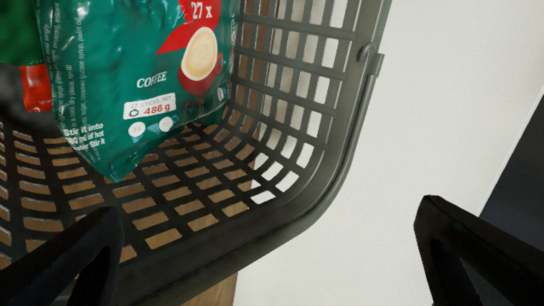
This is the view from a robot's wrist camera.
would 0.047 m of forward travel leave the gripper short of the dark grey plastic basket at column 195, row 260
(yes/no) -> yes
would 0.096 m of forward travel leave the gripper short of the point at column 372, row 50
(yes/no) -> yes
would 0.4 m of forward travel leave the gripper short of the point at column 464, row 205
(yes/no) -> no
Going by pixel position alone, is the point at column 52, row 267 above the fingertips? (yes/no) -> No.
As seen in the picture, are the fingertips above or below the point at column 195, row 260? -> In the picture, the fingertips are above the point at column 195, row 260.
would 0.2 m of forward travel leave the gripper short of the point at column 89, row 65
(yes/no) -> no
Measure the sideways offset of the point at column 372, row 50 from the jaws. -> From here, 0.091 m to the right.
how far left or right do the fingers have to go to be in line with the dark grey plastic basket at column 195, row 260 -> Around 0.056 m to the left.
